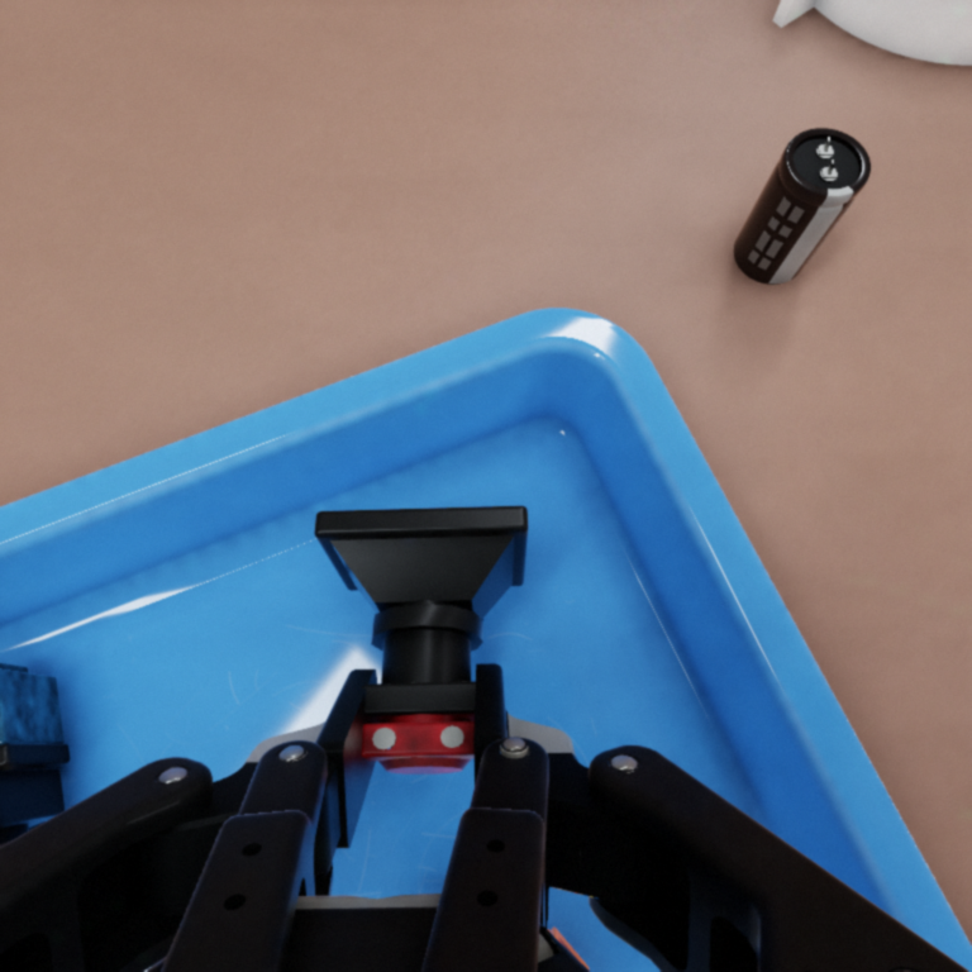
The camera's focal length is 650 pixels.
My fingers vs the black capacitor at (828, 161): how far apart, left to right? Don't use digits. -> One hundred twenty-three millimetres right
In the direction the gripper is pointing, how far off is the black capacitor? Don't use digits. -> Sixty-six millimetres
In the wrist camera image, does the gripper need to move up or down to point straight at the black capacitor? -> Up
